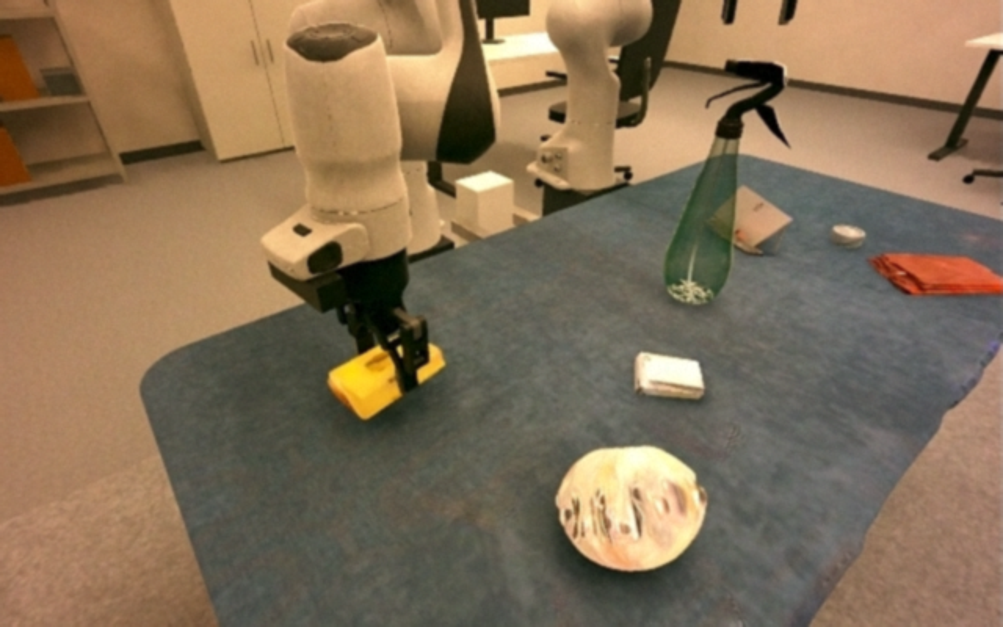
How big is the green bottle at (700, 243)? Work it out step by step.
Real size ≈ 23.4 cm
Edges: (691, 303), (718, 138)
Apparent size = sqrt((718 - 691)^2 + (303 - 138)^2) = 167 px
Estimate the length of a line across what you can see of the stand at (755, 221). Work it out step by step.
Real size ≈ 10.4 cm
Edges: (741, 252), (766, 200)
Apparent size = sqrt((766 - 741)^2 + (252 - 200)^2) = 58 px
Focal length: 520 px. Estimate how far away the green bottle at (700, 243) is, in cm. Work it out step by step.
Distance = focal length * real size / apparent size = 520 * 23.4 / 167 = 72.9 cm
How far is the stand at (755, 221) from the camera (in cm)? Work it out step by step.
Distance = focal length * real size / apparent size = 520 * 10.4 / 58 = 93.2 cm
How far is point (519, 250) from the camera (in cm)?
93.7
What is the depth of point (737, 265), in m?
0.888
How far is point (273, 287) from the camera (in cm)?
225.1
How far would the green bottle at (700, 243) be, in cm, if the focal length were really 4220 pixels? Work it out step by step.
Distance = focal length * real size / apparent size = 4220 * 23.4 / 167 = 591.3 cm
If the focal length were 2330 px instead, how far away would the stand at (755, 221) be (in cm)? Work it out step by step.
Distance = focal length * real size / apparent size = 2330 * 10.4 / 58 = 417.8 cm
